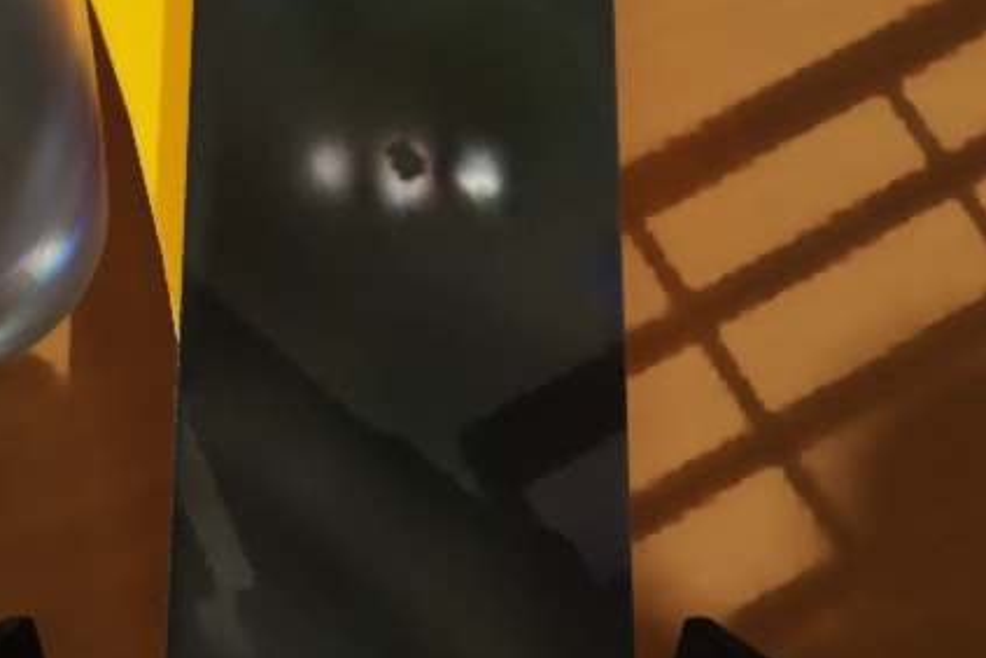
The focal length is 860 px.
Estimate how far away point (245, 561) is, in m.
0.129
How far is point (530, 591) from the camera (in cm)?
12.9
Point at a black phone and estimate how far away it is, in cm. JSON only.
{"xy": [474, 162], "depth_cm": 13.8}
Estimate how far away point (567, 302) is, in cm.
13.5
